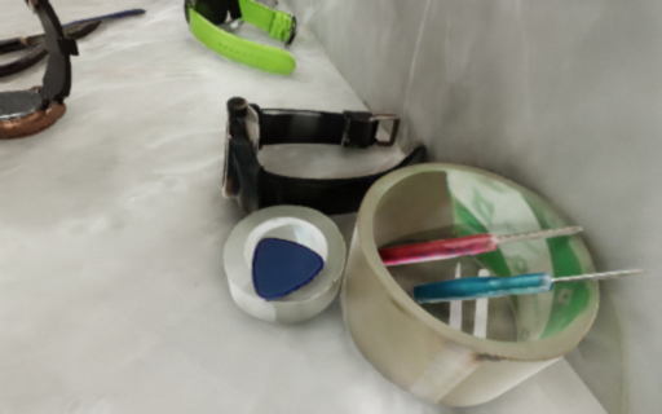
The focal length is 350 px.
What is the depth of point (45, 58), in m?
0.28
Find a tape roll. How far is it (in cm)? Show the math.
Position in the image: (296, 304)
Endpoints: (224, 263), (343, 263)
Size in the image = 343 - 224 = 119 px
Real size ≈ 4.9 cm
Depth = focal length × real size / size in the image = 350 × 4.9 / 119 = 14.4 cm
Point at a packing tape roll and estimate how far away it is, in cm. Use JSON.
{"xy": [407, 202], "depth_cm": 15.9}
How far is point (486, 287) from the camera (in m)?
0.13
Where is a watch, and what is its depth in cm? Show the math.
Position in the image: (264, 57)
Endpoints: (185, 12), (289, 46)
Size in the image = √((289 - 185)² + (46 - 12)²) = 109 px
Real size ≈ 9.8 cm
Depth = focal length × real size / size in the image = 350 × 9.8 / 109 = 31.5 cm
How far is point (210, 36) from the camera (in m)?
0.30
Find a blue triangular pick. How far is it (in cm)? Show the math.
Position in the image: (291, 272)
Endpoints: (252, 269), (321, 269)
Size in the image = 321 - 252 = 69 px
Real size ≈ 2.8 cm
Depth = focal length × real size / size in the image = 350 × 2.8 / 69 = 14.2 cm
